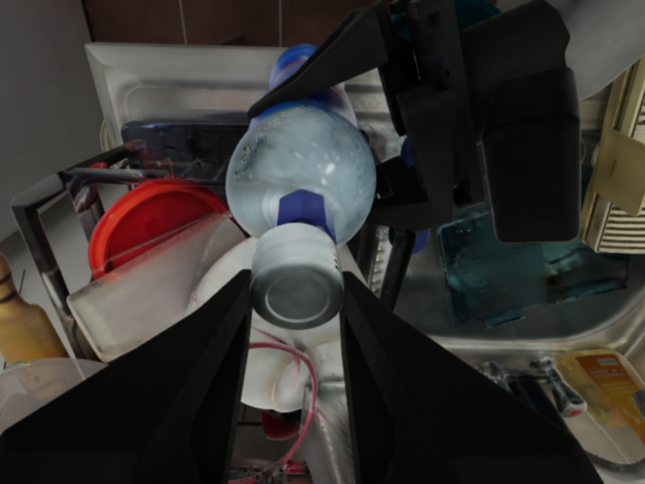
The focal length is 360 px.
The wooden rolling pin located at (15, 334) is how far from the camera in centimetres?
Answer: 27.6 cm
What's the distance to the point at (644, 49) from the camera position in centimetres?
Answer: 15.4 cm
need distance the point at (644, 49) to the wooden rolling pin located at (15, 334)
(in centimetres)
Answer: 42.8 cm
